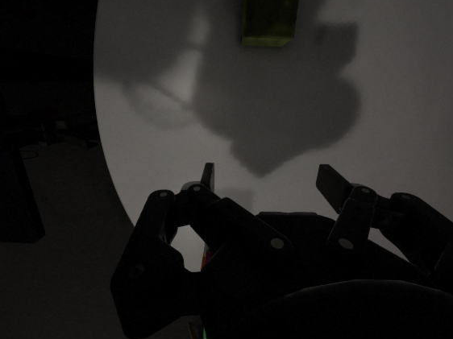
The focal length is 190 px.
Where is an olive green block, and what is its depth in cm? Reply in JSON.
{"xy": [269, 28], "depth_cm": 20.3}
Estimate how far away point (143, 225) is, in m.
0.086
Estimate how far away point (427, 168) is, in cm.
31.3
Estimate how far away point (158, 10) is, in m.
0.242
